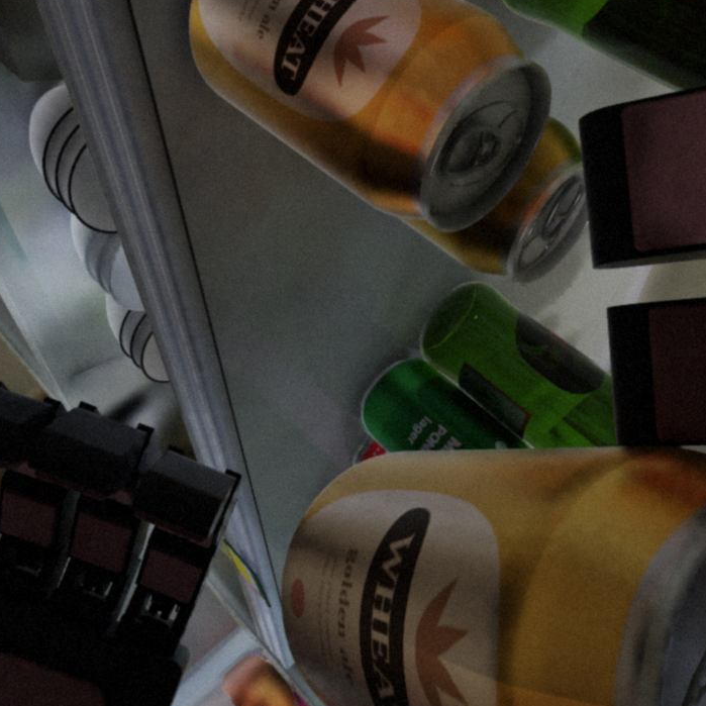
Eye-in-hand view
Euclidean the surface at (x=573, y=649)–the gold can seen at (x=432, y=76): 162 mm
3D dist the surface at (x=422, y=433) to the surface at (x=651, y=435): 384 mm
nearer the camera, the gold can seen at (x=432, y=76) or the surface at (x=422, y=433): the gold can seen at (x=432, y=76)
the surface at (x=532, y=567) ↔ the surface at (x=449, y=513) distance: 27 mm
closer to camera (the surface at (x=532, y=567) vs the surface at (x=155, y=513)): the surface at (x=532, y=567)
